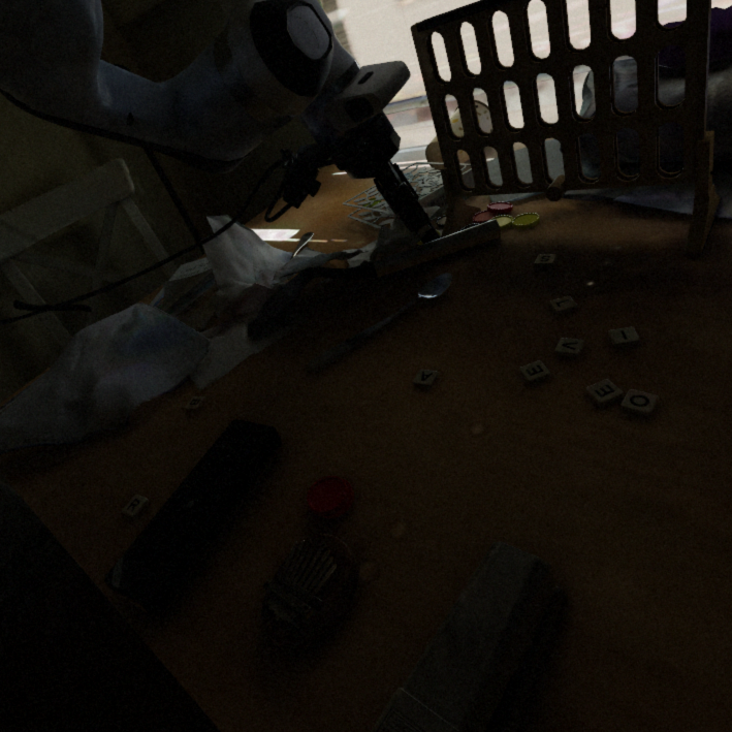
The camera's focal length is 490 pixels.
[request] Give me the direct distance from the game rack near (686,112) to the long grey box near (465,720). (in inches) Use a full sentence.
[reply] A string stretched from the game rack near (686,112) to the long grey box near (465,720) would measure 19.0 inches.
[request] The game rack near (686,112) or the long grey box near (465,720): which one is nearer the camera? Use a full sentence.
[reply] The game rack near (686,112) and the long grey box near (465,720) differ in depth, and the closer of them is the long grey box.
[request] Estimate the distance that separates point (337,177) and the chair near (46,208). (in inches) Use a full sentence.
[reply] The segment joining point (337,177) and the chair near (46,208) has a length of 29.8 inches.
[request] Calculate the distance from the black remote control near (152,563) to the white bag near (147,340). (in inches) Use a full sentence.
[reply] A straight line from the black remote control near (152,563) to the white bag near (147,340) would be 13.2 inches long.
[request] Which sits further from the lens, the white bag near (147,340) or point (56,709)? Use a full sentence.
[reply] Measured from the camera, the farther of point (56,709) and the white bag near (147,340) is point (56,709).
